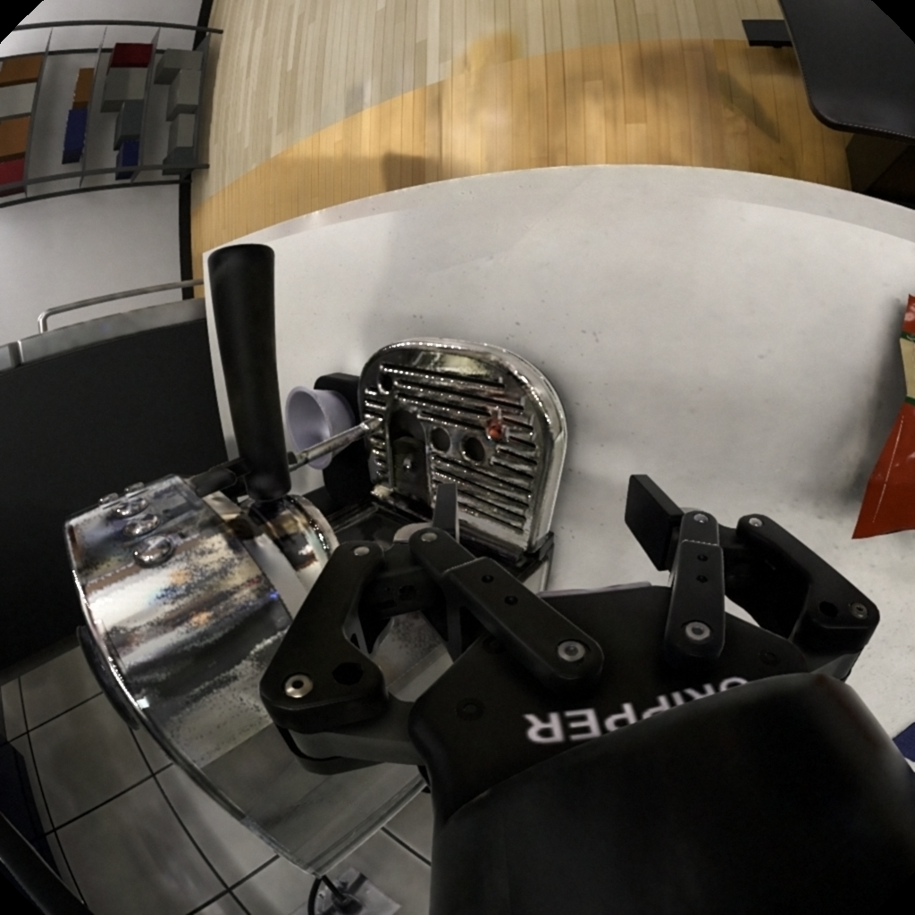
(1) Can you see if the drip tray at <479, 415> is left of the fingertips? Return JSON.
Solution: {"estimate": true}
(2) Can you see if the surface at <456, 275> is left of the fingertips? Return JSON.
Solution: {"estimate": true}
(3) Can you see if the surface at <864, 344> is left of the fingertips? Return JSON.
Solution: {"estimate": false}
